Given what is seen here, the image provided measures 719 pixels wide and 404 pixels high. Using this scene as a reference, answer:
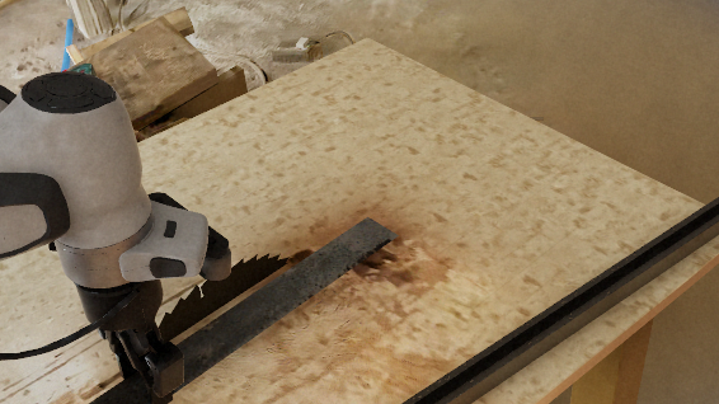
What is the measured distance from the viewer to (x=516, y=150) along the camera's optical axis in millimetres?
1276

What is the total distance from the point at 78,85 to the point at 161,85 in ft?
3.057

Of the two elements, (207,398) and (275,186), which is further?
(275,186)

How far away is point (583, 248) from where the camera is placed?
111.0 cm

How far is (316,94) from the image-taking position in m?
1.407

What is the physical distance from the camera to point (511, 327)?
39.66 inches

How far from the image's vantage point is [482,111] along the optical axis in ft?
4.460

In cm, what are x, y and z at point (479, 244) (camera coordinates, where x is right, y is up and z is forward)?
(15.2, -5.4, 111.8)

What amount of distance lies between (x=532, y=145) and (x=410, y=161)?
183 mm

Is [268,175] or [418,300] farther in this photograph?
[268,175]

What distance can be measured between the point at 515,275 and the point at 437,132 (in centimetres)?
31.8

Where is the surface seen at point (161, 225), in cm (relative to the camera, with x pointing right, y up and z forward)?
(-17.2, -2.1, 73.5)

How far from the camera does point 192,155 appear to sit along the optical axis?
4.196 feet

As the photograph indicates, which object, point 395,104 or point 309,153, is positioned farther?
point 395,104

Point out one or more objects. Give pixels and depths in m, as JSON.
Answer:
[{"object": "circular saw blade", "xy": [212, 296], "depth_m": 1.005}]

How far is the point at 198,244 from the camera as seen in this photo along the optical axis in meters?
0.731

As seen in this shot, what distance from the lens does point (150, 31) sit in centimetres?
169.2

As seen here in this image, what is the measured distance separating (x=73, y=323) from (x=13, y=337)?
0.071 metres
